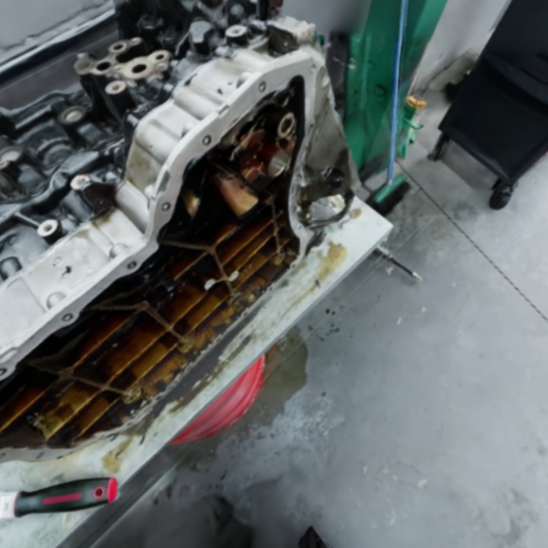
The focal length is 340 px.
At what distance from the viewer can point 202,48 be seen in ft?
1.050

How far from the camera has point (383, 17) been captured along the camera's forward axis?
99.0 centimetres

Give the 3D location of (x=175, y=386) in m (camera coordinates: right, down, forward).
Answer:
(-0.140, 0.157, 0.476)

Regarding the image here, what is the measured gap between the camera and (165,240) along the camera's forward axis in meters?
0.276

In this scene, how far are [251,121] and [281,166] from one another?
0.176ft

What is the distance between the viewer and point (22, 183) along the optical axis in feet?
1.165

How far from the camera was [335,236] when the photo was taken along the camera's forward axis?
0.577 meters

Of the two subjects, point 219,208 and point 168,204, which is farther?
point 219,208

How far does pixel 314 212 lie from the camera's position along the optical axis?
1.369 ft

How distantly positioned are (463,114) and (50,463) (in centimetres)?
182.0

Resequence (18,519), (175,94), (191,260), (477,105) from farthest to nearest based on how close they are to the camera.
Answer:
(477,105) → (18,519) → (191,260) → (175,94)

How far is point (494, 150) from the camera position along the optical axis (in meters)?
1.491

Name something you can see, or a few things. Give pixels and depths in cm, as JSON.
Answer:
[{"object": "grey engine block", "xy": [172, 233], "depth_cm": 29.8}]

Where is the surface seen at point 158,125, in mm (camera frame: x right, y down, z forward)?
(-91, -116, 257)

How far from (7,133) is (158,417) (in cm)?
41.0

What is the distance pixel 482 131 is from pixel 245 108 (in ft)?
5.321

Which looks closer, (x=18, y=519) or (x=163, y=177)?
(x=163, y=177)

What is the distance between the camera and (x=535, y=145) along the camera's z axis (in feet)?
4.428
